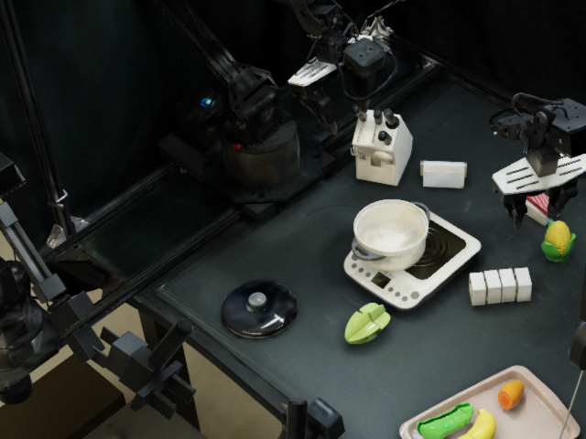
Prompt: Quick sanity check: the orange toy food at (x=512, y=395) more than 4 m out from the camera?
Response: Nope.

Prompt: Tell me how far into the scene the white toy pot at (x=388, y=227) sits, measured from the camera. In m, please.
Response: 2.08 m.

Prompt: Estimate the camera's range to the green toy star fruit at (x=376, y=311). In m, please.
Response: 1.94 m.

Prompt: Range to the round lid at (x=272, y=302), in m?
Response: 2.01 m.

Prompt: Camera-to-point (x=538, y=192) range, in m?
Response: 1.88 m.

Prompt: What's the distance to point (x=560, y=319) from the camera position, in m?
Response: 1.96 m.

